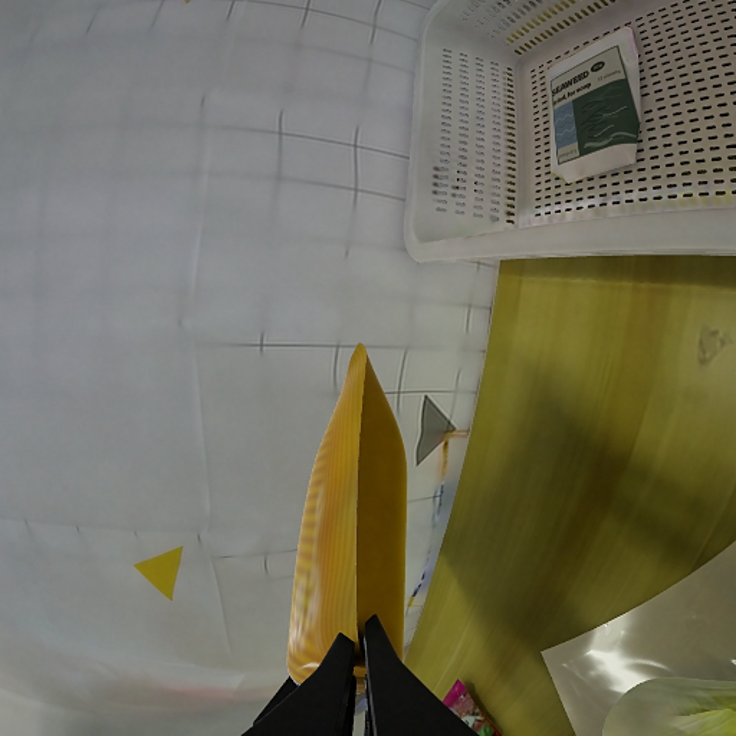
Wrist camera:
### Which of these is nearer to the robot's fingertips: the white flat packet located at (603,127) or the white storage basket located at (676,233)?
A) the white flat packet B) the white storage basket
B)

